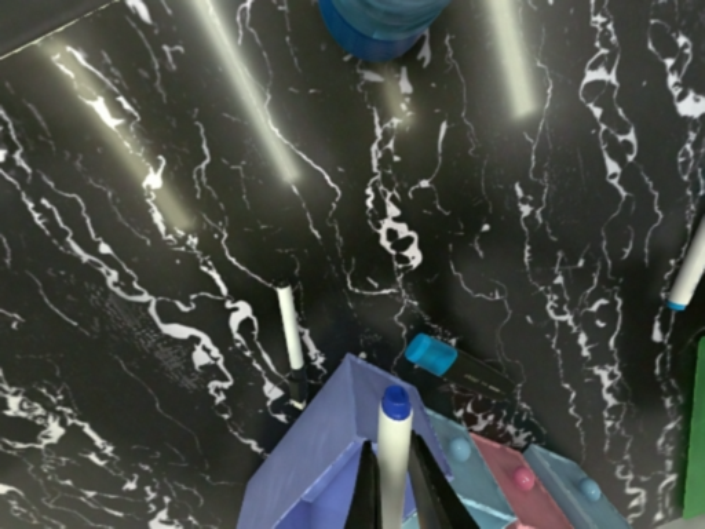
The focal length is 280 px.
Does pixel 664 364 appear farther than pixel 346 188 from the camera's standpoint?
Yes

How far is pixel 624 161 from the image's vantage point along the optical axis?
20.3cm

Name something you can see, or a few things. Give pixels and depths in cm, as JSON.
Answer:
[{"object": "white marker", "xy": [675, 302], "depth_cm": 24.1}, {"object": "light blue container", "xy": [588, 504], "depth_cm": 25.6}, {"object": "pink container", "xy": [517, 493], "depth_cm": 23.8}, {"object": "black highlighter", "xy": [468, 375], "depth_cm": 23.5}, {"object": "white stick", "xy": [293, 331], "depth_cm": 20.7}]

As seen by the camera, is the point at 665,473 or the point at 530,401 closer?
the point at 530,401

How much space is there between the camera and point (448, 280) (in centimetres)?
21.9

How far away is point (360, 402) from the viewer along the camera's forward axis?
189mm

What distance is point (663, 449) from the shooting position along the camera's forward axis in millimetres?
325

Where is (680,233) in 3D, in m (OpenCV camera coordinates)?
(0.264, -0.025, 0.229)

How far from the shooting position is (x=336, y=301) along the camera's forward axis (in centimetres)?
21.5

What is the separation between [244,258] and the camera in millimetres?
196

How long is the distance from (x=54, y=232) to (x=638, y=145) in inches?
15.43

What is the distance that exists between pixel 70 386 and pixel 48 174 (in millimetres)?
156

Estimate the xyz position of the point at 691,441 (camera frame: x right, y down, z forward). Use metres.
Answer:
(0.377, 0.196, 0.316)

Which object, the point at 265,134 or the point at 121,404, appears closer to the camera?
the point at 265,134

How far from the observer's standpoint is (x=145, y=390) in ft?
0.728

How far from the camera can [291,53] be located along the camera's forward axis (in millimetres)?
159

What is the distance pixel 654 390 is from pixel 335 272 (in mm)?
353

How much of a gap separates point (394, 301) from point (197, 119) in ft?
0.575
